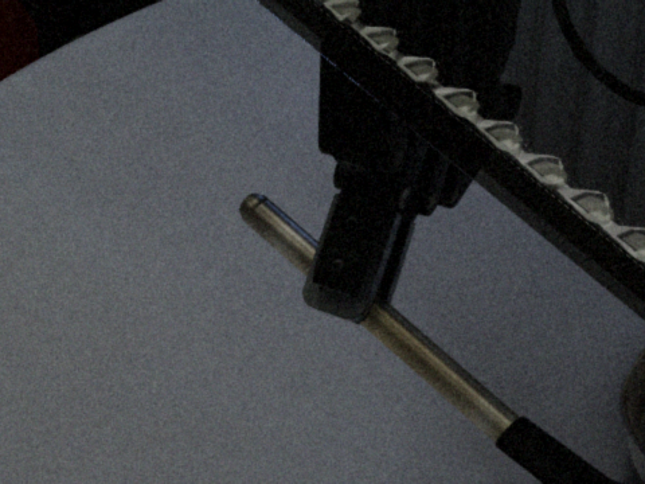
Q1. i need the depth for the turner at x=530, y=445
Use m. Number only.
A1. 0.588

Q2. i need the depth for the point at x=605, y=362
Use m. Number only.
A2. 0.761

Q3. i need the depth for the point at x=624, y=397
Use m. Number only.
A3. 0.711

Q4. i need the depth for the point at x=18, y=425
Use m. Number only.
A4. 0.732

Q5. i need the depth for the point at x=112, y=200
Use m. Number only.
A5. 0.831

Q6. i need the depth for the point at x=438, y=190
Use m. Number only.
A6. 0.632

Q7. How far does the point at x=360, y=395 lie from the point of view of this shot, in m? Number only.
A7. 0.745

